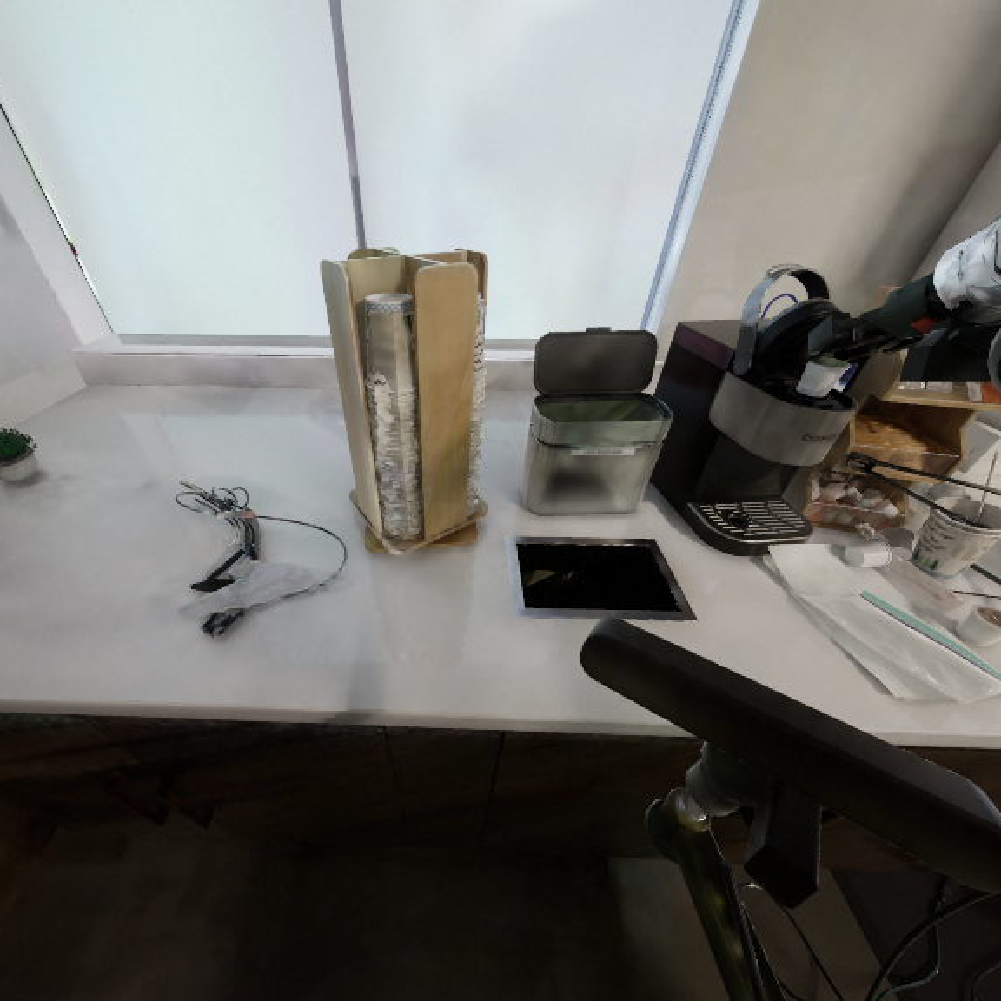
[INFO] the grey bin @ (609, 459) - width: 0.24 meters
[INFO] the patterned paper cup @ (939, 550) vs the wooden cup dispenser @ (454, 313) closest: the wooden cup dispenser
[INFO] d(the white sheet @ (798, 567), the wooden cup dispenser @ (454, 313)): 0.73 meters
